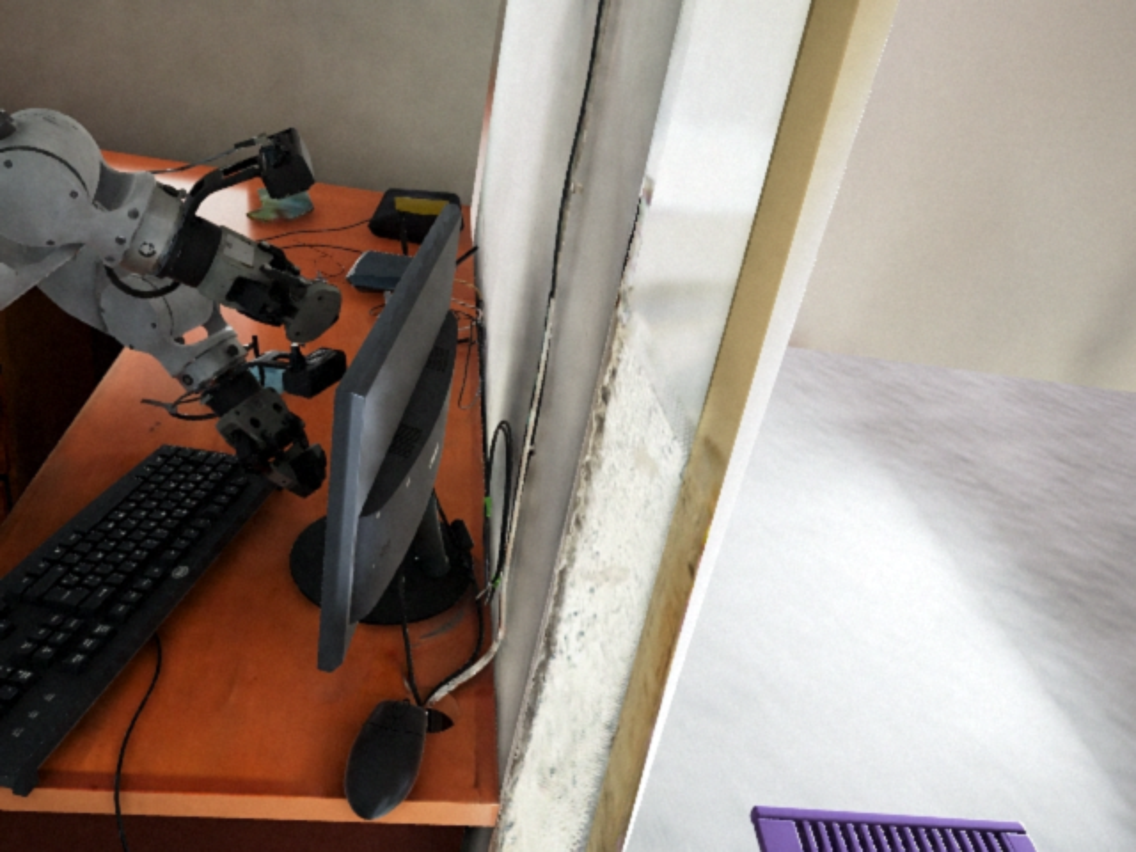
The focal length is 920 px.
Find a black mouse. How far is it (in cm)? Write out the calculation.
Location: (373, 776)
Edges: (369, 819), (399, 701)
Size in pixels = sqrt((399 - 369)^2 + (819 - 701)^2) = 122 px
Actual size: about 10.4 cm
Depth = focal length * actual size / size in pixels = 920 * 10.4 / 122 = 78.4 cm
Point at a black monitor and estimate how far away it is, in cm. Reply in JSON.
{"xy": [403, 382], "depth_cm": 84.8}
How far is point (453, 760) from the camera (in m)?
0.82
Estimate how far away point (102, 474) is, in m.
1.07
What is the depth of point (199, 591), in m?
0.94
